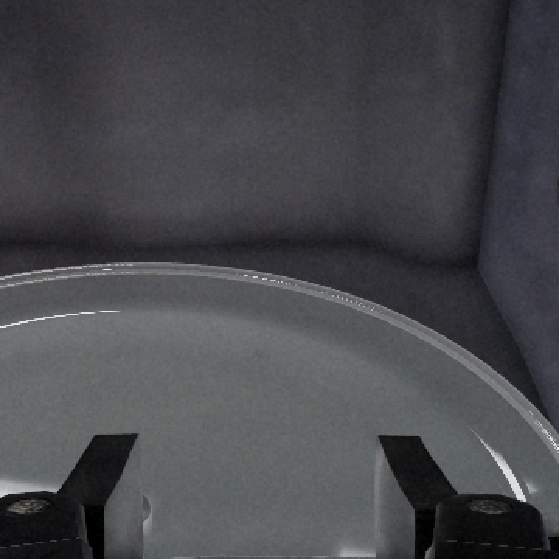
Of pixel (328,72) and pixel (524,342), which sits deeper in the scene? Pixel (328,72).
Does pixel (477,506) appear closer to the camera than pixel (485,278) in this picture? Yep.
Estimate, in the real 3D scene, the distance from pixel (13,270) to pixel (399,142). ~15.7 cm.
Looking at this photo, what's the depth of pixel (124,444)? ~13.6 cm.
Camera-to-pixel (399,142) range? ~33.8 cm.
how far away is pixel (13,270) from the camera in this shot ~35.1 cm.
